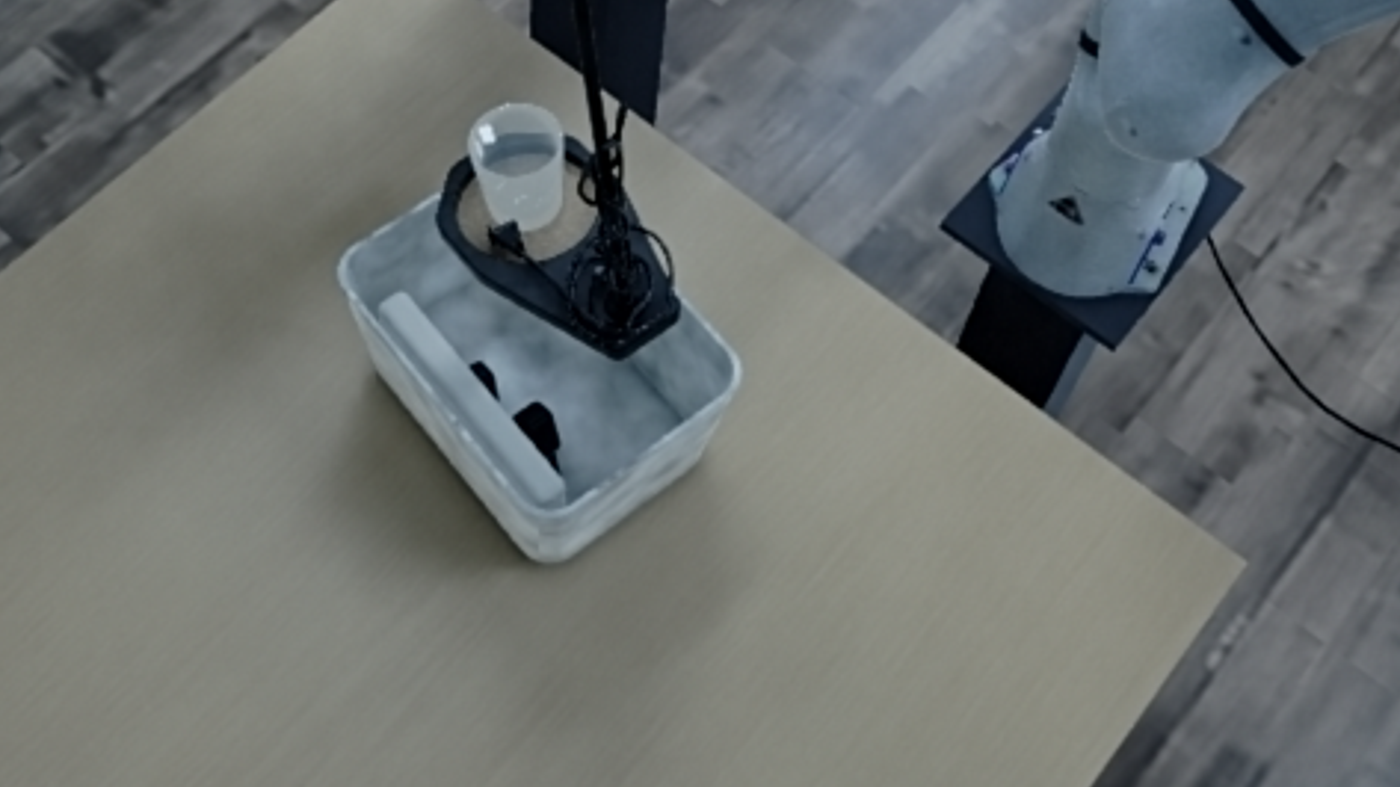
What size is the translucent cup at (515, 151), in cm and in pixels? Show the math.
Actual size ~ 9.3 cm
Endpoints: (515, 103), (515, 221)
Size in pixels = 221 - 103 = 118 px
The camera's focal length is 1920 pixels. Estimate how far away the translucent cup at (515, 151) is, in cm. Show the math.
Depth = focal length * actual size / size in pixels = 1920 * 9.3 / 118 = 151.3 cm
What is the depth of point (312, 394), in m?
1.707
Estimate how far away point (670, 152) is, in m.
1.871
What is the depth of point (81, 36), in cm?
284.3
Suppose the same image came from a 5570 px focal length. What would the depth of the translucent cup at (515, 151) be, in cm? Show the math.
Depth = focal length * actual size / size in pixels = 5570 * 9.3 / 118 = 439.0 cm
